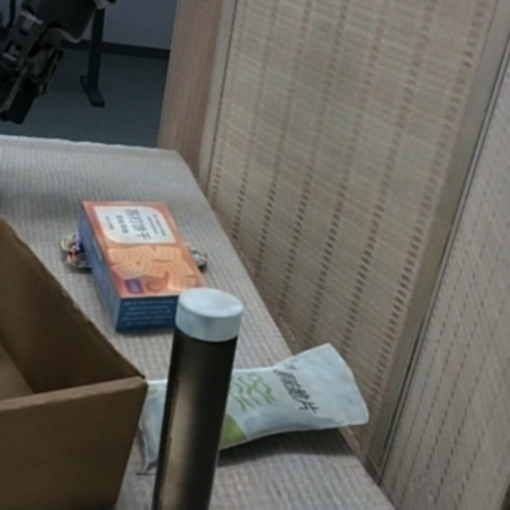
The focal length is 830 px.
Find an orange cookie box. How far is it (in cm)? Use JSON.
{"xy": [123, 257], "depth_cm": 85.3}
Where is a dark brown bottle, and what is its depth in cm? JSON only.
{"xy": [187, 391], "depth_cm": 51.2}
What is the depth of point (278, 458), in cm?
66.8
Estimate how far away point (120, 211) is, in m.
0.941
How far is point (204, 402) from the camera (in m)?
0.515
